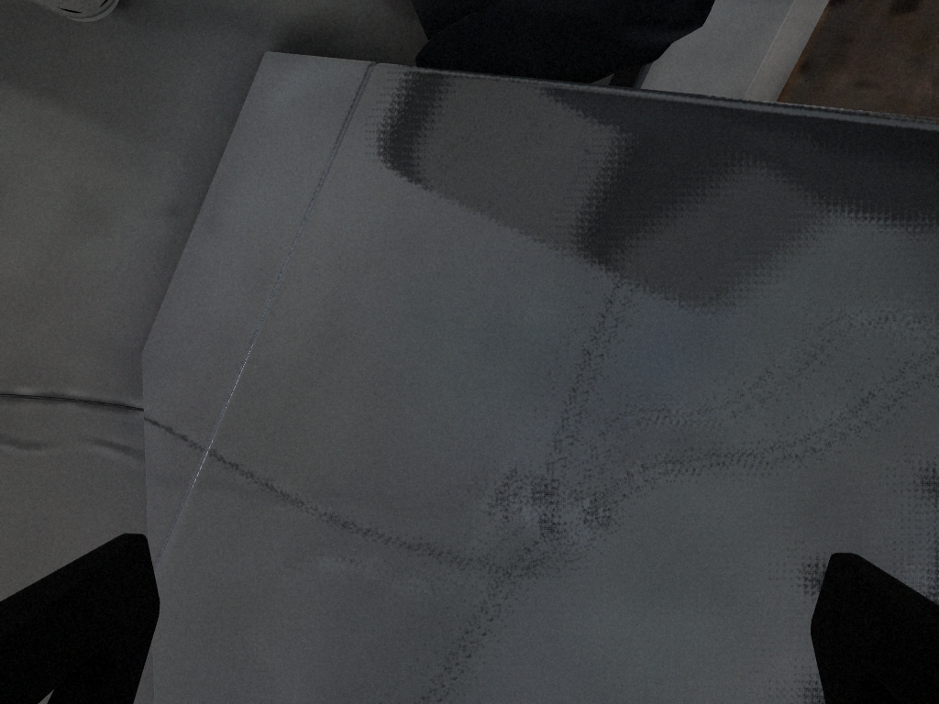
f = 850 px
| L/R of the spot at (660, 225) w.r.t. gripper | Right. |
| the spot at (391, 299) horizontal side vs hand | Left. |
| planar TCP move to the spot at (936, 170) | 10.3 cm right and 2.3 cm up. |
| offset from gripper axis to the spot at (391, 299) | 5.9 cm left and 12.0 cm down. |
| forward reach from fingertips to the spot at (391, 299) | 34.3 cm. |
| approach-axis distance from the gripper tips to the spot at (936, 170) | 11.4 cm. |
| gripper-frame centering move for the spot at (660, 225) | 5.5 cm right and 1.7 cm down. |
